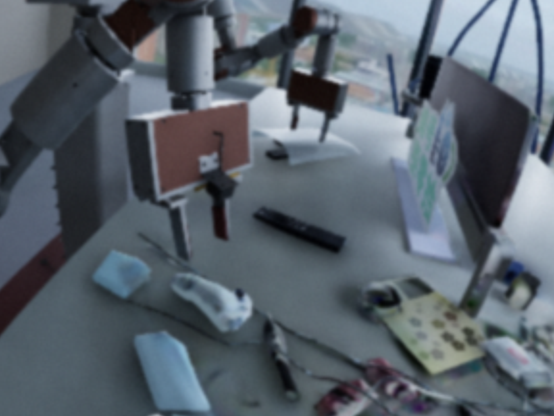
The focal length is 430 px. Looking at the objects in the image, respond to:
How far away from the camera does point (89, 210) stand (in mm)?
949

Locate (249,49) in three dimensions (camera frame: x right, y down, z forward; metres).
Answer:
(-0.091, -0.461, 1.194)

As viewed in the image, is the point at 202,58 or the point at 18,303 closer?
the point at 202,58

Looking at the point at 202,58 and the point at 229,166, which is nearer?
the point at 202,58

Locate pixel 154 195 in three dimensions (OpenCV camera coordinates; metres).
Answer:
(-0.124, -0.013, 0.423)

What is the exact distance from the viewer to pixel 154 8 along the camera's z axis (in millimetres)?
381

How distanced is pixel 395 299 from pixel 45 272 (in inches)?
41.16

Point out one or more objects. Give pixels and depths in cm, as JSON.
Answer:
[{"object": "white game controller", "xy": [227, 309], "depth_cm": 49.8}]

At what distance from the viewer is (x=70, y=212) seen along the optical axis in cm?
96.6

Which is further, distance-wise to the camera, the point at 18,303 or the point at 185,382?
the point at 18,303

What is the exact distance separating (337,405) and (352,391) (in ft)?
0.092

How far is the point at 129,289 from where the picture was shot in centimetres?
54.3

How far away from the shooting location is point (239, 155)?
0.511 metres

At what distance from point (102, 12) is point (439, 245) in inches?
32.49

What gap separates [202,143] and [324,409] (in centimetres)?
31.5

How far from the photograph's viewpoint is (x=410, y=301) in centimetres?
61.3

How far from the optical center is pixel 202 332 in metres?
0.511

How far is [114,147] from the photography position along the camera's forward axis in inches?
36.87
